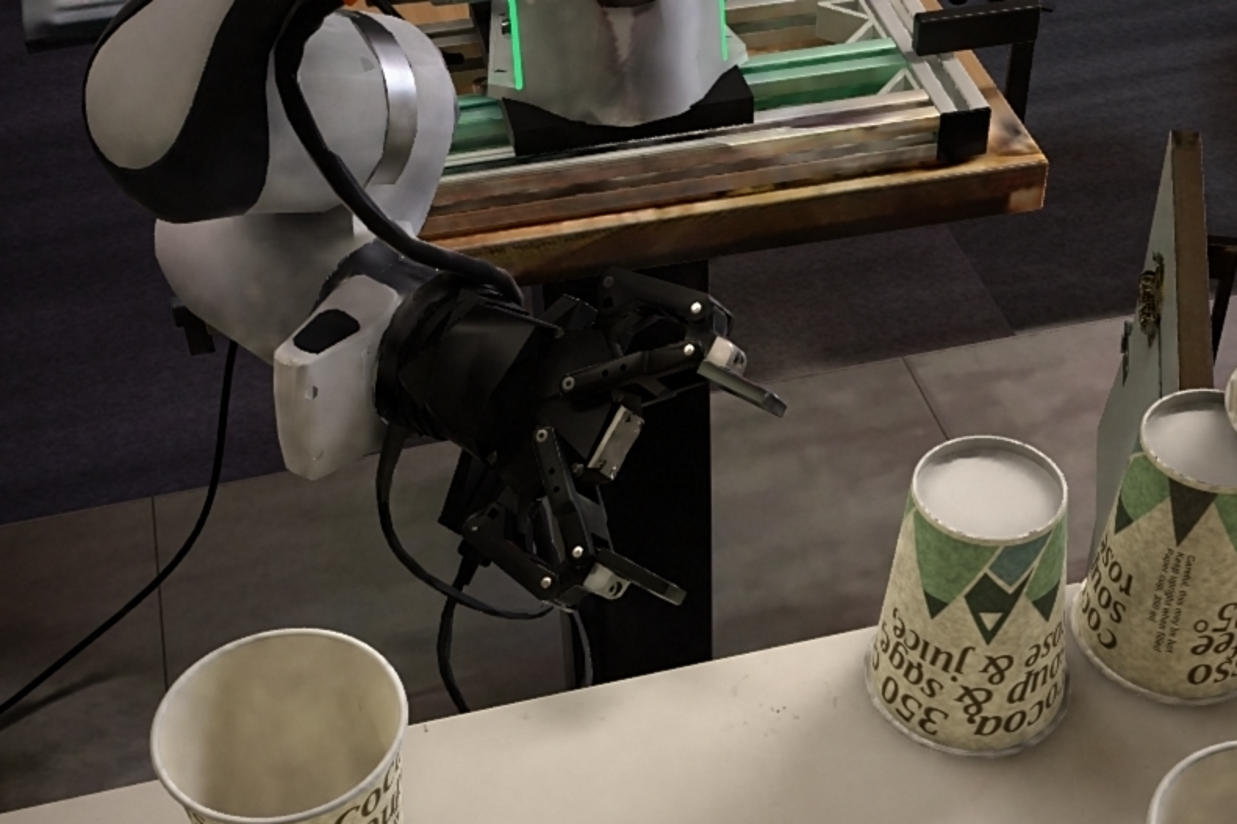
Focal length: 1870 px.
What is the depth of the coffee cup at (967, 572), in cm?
79.0
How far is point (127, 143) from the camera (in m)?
0.799
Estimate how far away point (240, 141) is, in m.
0.795
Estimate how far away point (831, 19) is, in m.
1.442
